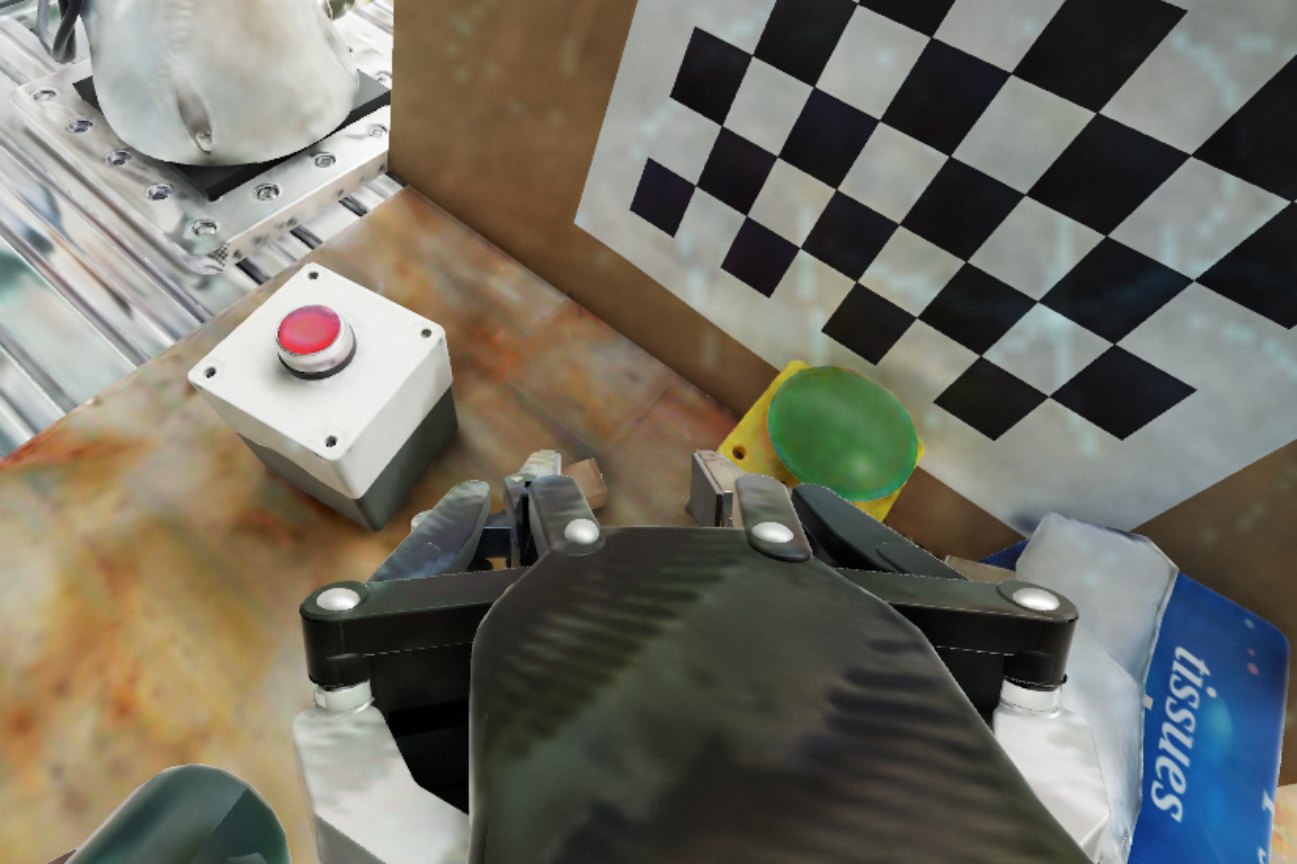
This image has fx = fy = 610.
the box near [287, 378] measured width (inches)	4
